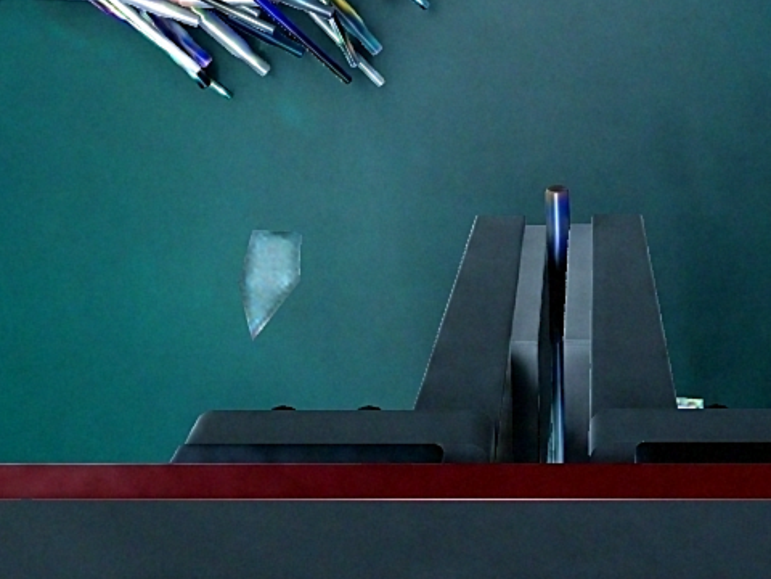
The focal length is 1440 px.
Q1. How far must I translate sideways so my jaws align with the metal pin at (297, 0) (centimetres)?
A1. Left 6.0 centimetres

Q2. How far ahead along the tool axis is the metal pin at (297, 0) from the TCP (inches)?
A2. Approximately 5.3 inches

